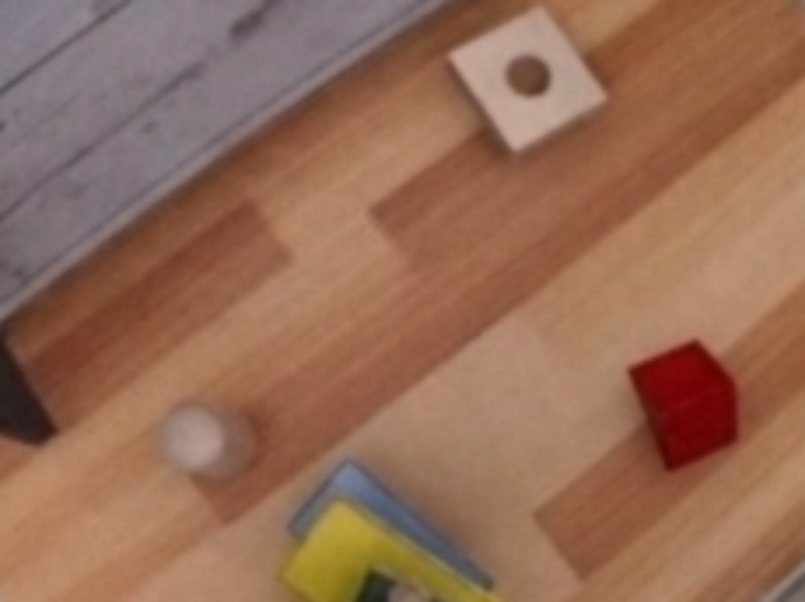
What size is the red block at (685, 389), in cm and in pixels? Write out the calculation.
Actual span: about 4.0 cm
Edge pixels: (670, 350), (711, 454)
Span in pixels = sqrt((711 - 670)^2 + (454 - 350)^2) = 112 px
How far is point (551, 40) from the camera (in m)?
0.330
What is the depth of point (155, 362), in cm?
31.8
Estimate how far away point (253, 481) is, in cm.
31.0
